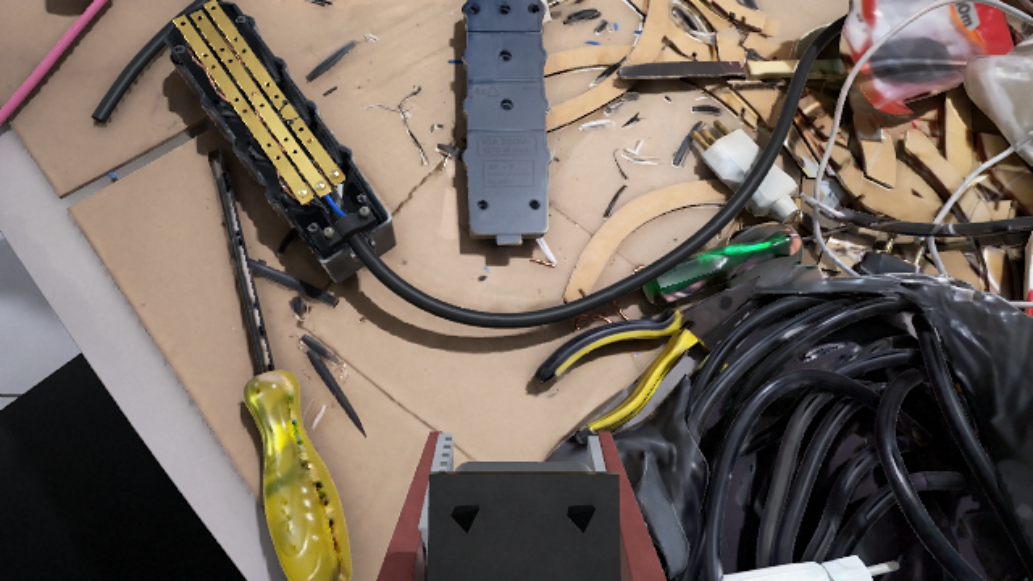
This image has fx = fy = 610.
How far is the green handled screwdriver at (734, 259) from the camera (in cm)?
36.2
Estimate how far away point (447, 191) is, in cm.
36.6
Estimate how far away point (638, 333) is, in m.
0.331
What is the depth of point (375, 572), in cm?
29.9
